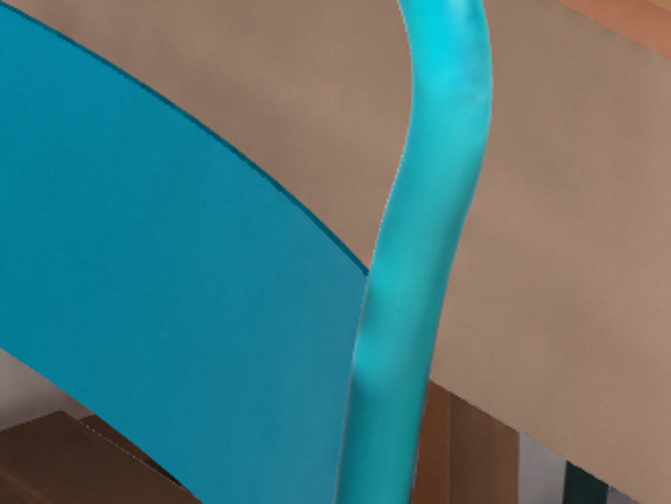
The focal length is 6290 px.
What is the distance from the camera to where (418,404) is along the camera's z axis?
155.9cm

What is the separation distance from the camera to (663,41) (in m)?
1.705

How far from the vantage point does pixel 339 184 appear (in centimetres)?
185.4

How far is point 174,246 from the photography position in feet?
5.514

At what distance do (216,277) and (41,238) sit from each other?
89 mm

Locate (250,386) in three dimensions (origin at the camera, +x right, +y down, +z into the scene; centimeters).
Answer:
(-2.2, 3.5, 164.7)

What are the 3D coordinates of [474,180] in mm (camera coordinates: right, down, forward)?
(34, -18, 1541)

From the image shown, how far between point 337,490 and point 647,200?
0.200 metres

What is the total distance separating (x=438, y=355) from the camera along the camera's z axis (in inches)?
72.37

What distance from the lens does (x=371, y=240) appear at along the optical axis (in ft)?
6.065

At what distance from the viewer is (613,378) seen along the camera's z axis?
5.812 ft

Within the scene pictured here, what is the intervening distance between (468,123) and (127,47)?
15.91 inches

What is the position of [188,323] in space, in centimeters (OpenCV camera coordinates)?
(-3.9, 1.9, 167.7)

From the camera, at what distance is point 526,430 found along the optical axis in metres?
1.813

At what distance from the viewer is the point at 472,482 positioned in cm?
267.2
